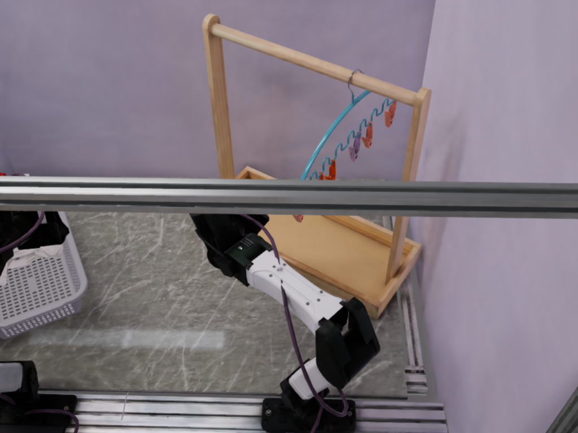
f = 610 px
| the blue hanger at [368, 142] depth value | 1.4 m. |
| the plastic basket at [78, 287] depth value | 1.5 m. |
| the spot at pixel [241, 208] depth value | 0.5 m. |
